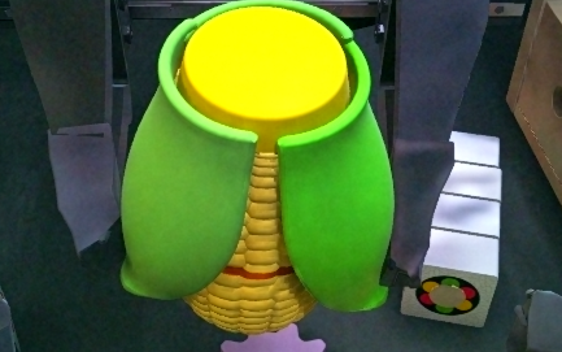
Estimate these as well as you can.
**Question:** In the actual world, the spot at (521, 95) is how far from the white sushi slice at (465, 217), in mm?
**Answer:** I'd say 128 mm.

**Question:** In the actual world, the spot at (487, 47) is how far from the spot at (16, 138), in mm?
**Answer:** I'd say 301 mm.

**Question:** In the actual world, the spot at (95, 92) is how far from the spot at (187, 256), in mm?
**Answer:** I'd say 47 mm.

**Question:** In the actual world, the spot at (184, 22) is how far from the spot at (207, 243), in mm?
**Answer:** I'd say 36 mm.

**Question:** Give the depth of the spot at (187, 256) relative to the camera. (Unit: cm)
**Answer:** Close to 13.2 cm.

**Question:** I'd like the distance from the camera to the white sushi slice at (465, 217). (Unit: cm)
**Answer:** About 35.1 cm from the camera.

